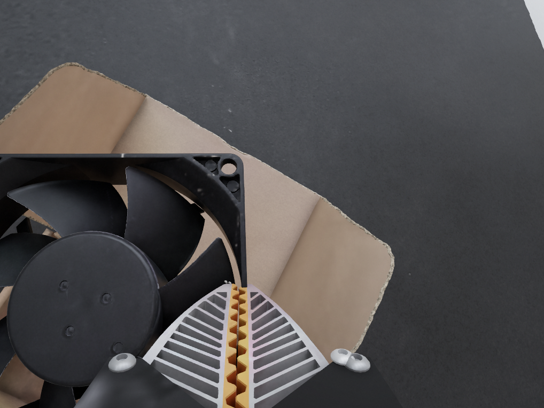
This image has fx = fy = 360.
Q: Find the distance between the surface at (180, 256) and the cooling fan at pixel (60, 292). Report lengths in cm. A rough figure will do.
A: Approx. 4 cm
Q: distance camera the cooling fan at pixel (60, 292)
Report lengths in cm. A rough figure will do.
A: Approx. 10 cm
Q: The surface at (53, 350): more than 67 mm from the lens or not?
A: Yes
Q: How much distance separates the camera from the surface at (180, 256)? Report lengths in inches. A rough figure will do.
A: Approx. 5 in
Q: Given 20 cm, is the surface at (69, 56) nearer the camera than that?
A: No
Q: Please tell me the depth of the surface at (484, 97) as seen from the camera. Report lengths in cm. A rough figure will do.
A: Approx. 58 cm
